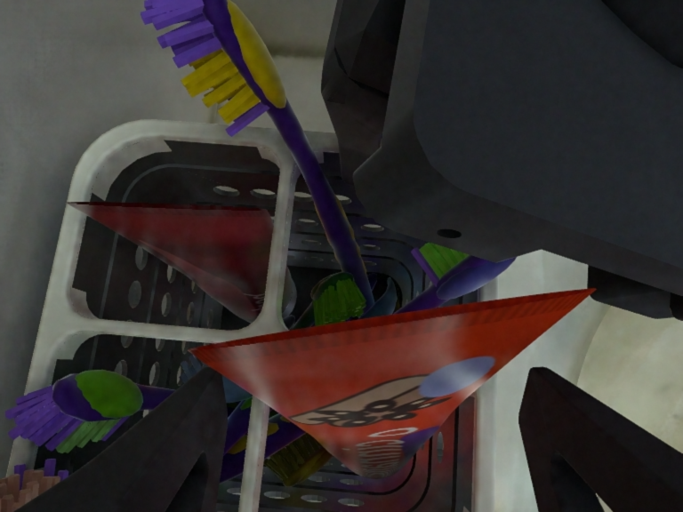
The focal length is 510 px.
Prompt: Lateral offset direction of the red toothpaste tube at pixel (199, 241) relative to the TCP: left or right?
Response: left

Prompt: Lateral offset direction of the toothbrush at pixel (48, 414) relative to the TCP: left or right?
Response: left

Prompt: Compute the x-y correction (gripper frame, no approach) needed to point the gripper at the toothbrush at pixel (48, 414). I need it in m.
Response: left by 0.073 and down by 0.019

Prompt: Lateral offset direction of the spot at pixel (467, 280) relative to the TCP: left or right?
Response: right

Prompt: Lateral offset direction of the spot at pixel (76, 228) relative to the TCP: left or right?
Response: left

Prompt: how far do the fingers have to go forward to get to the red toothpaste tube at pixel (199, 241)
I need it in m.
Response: 0.054

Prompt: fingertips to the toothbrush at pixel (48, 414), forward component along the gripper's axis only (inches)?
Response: 0.5

